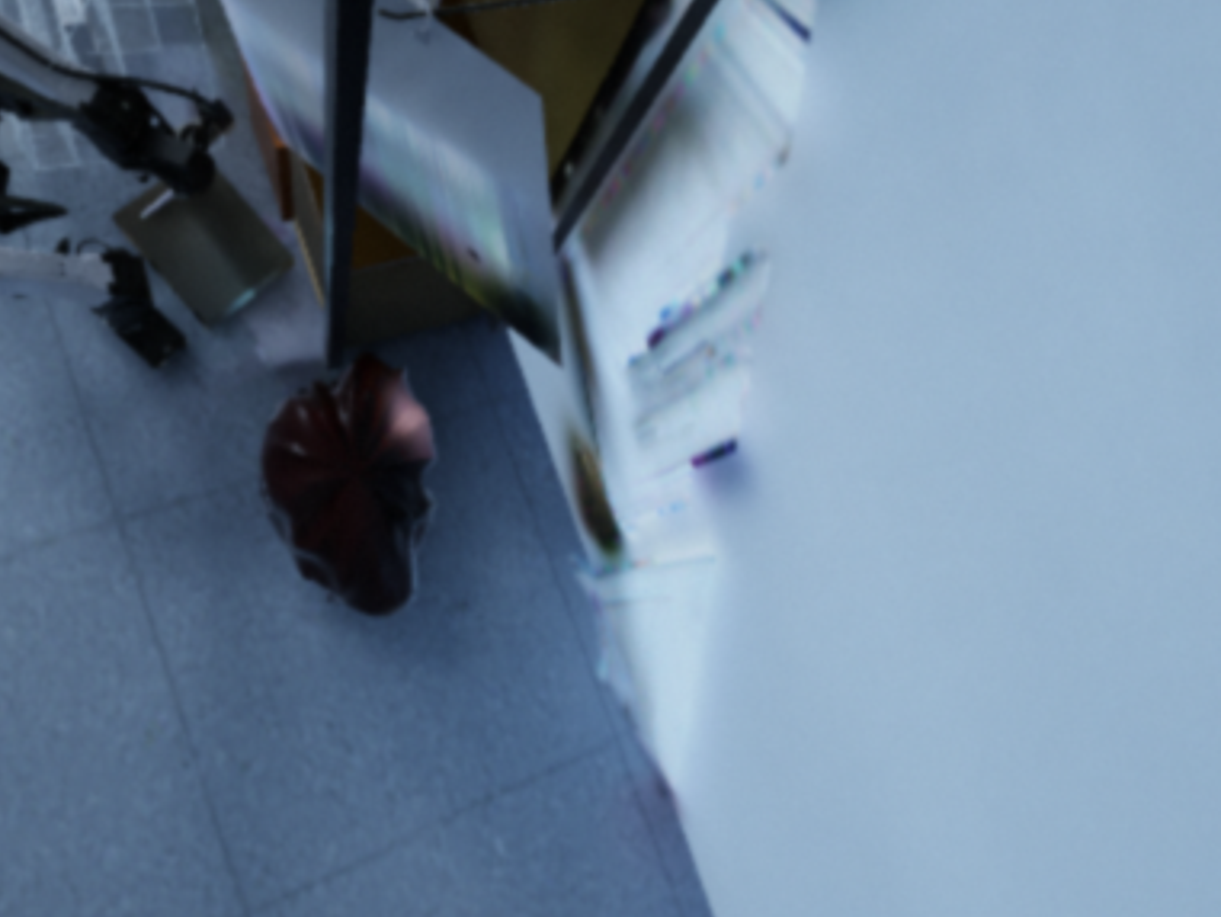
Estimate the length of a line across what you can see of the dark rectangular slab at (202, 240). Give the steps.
Actual size ~ 18.1 cm
Endpoints: (160, 277), (246, 203)
Apparent size = sqrt((246 - 160)**2 + (277 - 203)**2) = 113 px
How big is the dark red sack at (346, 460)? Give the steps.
Actual size ~ 34.0 cm
Endpoints: (346, 369), (346, 608)
Apparent size = 608 - 369 = 239 px
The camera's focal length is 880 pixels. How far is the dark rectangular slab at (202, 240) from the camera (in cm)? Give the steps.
Depth = focal length * actual size / apparent size = 880 * 18.1 / 113 = 141.0 cm
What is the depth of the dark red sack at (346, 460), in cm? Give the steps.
Depth = focal length * actual size / apparent size = 880 * 34.0 / 239 = 125.2 cm
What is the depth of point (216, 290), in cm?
140.0
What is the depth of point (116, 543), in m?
1.322
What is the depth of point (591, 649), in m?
1.494
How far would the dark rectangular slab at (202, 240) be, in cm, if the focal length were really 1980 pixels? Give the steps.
Depth = focal length * actual size / apparent size = 1980 * 18.1 / 113 = 317.2 cm
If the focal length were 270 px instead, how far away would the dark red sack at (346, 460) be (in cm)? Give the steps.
Depth = focal length * actual size / apparent size = 270 * 34.0 / 239 = 38.4 cm
